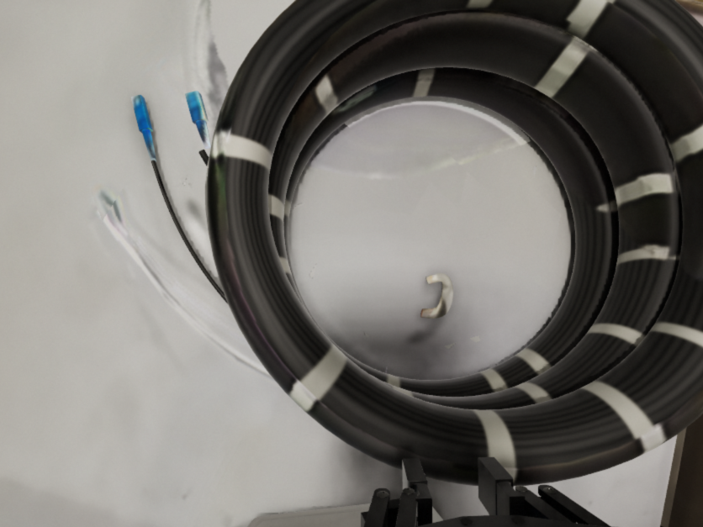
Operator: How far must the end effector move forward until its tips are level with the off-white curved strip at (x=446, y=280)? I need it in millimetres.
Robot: 162 millimeters
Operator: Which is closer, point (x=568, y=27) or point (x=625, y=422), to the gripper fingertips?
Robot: Point (x=625, y=422)
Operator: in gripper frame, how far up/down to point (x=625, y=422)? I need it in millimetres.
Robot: 14 millimeters up
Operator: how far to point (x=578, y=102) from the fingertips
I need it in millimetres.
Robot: 265 millimeters
